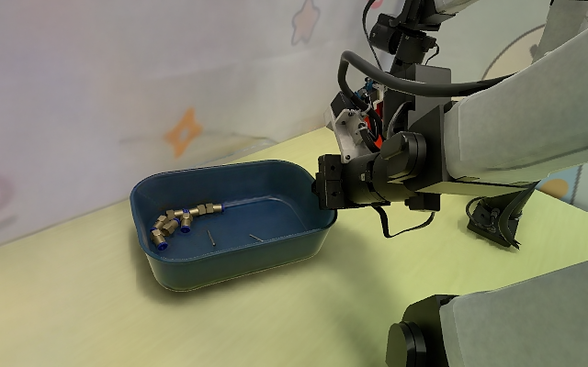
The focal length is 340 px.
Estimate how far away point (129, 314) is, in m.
0.363
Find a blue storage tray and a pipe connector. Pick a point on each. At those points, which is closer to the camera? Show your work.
Blue storage tray: at (294, 224), depth ≈ 51.9 cm
Pipe connector: at (158, 235), depth ≈ 44.2 cm
Compare the depths: 44.2 < 51.9
Answer: pipe connector
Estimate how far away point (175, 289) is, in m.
0.381
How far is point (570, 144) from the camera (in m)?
0.159
